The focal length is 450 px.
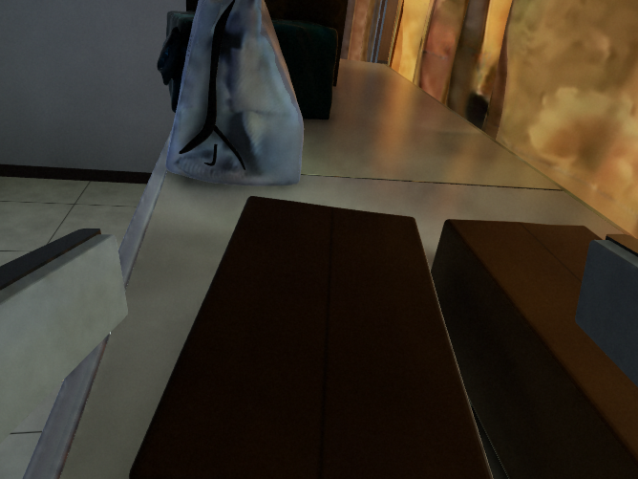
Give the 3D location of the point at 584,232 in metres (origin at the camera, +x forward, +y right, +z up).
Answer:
(0.234, 0.141, 0.004)

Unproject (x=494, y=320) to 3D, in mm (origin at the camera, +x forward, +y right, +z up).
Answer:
(180, 71, -33)

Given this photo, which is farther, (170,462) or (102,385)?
(102,385)

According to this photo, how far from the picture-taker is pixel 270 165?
14.15 inches

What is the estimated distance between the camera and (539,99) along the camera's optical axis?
21.11 inches

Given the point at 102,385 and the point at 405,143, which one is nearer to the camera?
the point at 102,385

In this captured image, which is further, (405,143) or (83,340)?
(405,143)

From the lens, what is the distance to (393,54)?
1029 mm

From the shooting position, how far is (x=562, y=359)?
0.14 meters

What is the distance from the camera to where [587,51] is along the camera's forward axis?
491 millimetres

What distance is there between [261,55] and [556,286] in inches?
9.35

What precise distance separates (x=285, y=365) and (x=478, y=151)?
47.6 centimetres

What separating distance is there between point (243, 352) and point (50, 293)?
7.0 centimetres

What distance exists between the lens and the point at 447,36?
0.82 meters

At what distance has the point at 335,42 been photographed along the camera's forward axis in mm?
606

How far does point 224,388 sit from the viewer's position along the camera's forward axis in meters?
0.12

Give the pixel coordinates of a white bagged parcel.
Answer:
(223, 114)
